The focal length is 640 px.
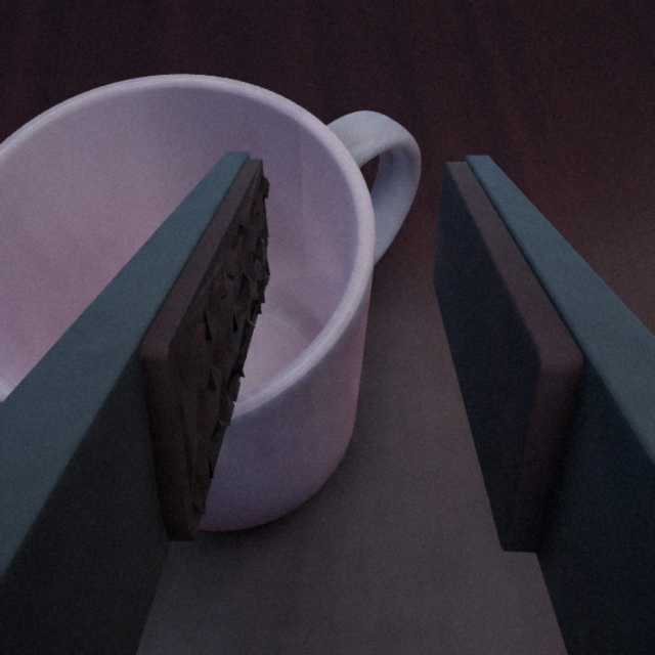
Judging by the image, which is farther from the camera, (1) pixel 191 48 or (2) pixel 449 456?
(1) pixel 191 48

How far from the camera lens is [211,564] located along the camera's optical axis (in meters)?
0.18

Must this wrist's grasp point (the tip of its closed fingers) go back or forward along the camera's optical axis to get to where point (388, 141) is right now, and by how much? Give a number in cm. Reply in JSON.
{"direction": "forward", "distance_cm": 5.9}

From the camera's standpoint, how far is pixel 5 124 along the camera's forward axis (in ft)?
0.86

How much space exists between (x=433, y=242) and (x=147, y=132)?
118mm

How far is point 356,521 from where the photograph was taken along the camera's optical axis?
190mm

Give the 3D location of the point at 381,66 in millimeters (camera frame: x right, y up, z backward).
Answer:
(23, 112, -275)

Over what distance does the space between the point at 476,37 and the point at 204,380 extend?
0.895 feet

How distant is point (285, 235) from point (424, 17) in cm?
16.8

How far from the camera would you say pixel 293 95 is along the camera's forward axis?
0.27 m

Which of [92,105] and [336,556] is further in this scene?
[336,556]

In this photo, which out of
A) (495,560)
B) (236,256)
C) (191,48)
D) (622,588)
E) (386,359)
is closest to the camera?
(622,588)

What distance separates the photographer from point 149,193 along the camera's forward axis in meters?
0.17

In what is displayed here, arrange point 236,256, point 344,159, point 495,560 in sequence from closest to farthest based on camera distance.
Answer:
point 236,256
point 344,159
point 495,560

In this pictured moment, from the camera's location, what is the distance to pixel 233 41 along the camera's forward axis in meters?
0.28

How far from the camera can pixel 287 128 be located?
0.14 meters

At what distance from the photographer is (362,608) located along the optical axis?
0.18 metres

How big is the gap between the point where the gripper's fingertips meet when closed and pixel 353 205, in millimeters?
29

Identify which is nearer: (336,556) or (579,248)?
(336,556)

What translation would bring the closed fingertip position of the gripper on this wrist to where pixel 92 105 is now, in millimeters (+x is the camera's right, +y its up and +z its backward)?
(-54, 32, -41)

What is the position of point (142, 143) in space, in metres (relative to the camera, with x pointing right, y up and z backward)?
(-0.043, 0.043, -0.151)

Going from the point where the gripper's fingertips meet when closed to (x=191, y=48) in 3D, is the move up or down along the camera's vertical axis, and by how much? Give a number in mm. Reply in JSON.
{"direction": "up", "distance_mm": 106}

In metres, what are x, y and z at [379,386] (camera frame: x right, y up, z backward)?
(0.017, -0.019, -0.209)

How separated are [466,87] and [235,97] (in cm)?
16.0

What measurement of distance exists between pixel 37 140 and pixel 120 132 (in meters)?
0.02

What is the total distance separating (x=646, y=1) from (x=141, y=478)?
1.094 ft

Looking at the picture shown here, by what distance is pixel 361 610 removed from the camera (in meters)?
0.18
